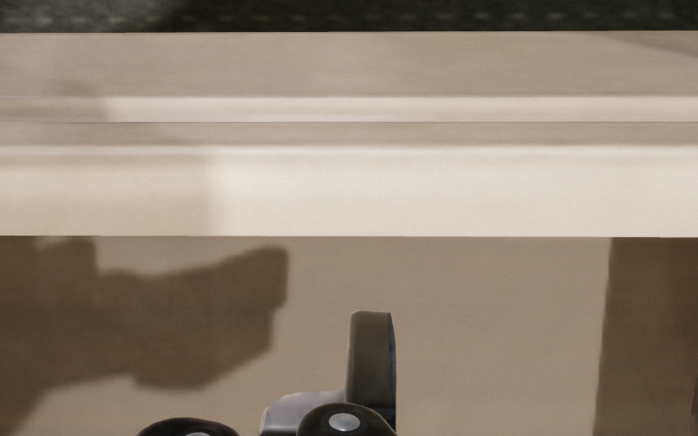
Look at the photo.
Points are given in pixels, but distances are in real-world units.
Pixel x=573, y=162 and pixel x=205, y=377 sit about 19.3 cm from each other.
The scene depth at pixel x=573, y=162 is 18.7 cm.
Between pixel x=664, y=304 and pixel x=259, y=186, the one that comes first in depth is pixel x=259, y=186.
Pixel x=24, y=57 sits 28.3 cm from the camera.
